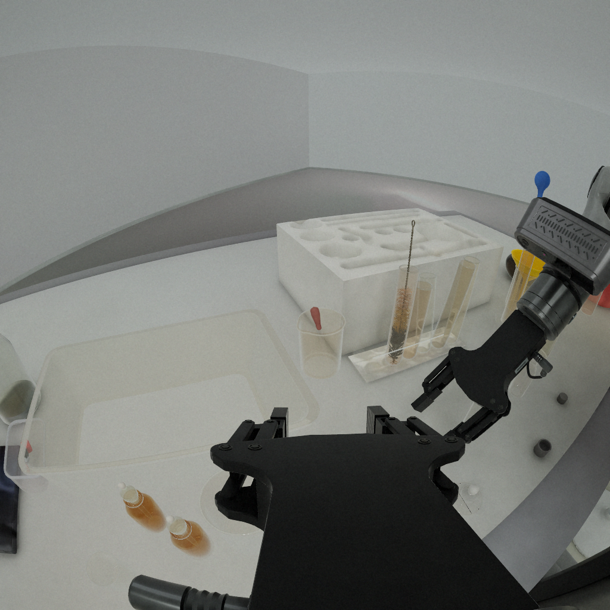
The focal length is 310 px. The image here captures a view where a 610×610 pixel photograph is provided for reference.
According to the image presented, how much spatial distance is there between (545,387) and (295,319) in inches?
20.53

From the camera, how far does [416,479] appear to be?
70 mm

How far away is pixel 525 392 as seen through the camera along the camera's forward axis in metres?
0.436

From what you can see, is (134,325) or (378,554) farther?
(134,325)

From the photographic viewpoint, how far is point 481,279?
0.629 m

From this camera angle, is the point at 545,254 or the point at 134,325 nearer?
the point at 545,254

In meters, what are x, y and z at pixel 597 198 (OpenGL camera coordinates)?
(0.305, 0.112, -0.206)

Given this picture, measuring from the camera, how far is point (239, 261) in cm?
89.6

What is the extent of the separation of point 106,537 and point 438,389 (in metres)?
0.430

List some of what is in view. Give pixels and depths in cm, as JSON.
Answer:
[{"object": "clear acrylic test tube rack", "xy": [365, 365], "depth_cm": 47.2}, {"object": "clear glass test tube", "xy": [467, 267], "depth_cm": 43.4}]

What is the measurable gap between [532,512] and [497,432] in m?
0.140

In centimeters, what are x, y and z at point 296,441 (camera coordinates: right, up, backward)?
(-0.3, -5.0, -10.6)

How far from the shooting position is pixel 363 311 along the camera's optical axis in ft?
1.675

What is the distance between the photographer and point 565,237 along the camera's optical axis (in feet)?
0.548

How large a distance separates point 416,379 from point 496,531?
0.926 ft

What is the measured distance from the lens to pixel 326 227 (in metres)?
0.672

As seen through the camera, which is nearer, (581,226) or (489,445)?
(581,226)

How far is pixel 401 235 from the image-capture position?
0.639 m
